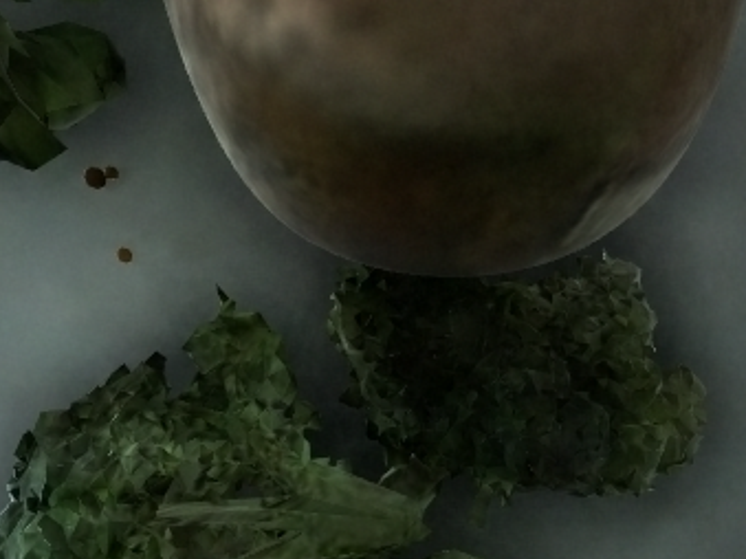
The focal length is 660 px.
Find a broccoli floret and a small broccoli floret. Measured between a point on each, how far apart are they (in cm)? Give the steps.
Broccoli floret: pixel (115, 491), depth ≈ 6.7 cm
Small broccoli floret: pixel (513, 366), depth ≈ 7.3 cm
Offset in the image plane ≈ 4.3 cm
Depth offset = 7.3 - 6.7 = 0.6 cm
Total distance = √(offset in the image plane² + depth offset²) = √(4.3² + 0.6²) = 4.3 cm
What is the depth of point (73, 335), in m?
0.094
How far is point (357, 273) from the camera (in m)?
0.077
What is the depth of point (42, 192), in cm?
9.4
